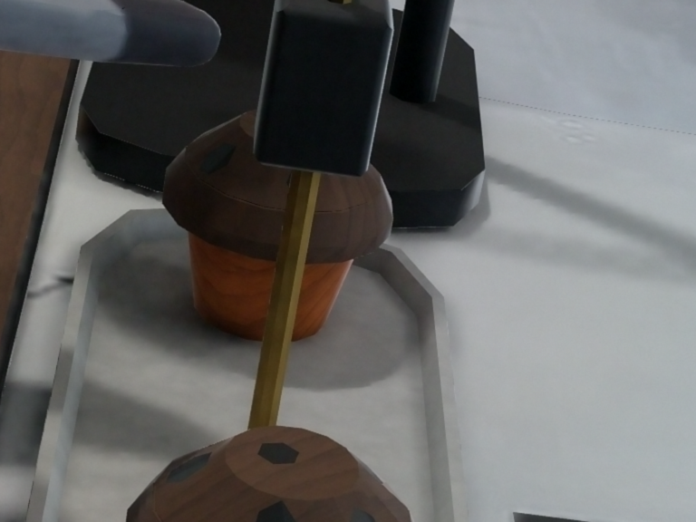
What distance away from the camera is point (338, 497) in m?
0.349

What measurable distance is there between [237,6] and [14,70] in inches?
2.77

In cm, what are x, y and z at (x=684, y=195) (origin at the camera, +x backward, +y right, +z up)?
(-59.3, 8.8, 1.7)

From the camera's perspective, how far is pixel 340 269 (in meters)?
0.474

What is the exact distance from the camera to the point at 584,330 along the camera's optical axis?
0.515m

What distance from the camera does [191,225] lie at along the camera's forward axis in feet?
1.516

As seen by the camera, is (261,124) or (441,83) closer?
(261,124)

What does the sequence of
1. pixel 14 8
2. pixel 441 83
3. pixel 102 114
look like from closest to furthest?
1. pixel 14 8
2. pixel 102 114
3. pixel 441 83

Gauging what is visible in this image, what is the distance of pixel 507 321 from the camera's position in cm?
51.2

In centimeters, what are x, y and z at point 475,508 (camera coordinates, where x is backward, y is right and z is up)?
(-44.0, 2.5, -4.8)

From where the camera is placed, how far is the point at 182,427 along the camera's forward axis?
44.2 cm

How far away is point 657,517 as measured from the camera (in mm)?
448

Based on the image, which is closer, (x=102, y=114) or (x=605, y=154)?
(x=102, y=114)

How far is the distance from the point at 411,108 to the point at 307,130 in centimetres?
19.7

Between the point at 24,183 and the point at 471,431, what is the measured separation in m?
0.132

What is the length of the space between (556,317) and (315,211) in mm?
84

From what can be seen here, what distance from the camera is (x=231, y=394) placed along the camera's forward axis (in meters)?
0.456

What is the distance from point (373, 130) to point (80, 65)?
22.6 centimetres

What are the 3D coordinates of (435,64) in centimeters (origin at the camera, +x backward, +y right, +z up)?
(-58.5, 2.2, 5.0)

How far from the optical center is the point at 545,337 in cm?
50.8

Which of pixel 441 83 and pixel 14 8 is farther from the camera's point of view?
pixel 441 83

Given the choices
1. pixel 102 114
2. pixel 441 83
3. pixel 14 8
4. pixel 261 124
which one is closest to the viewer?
pixel 14 8

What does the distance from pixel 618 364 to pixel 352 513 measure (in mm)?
165
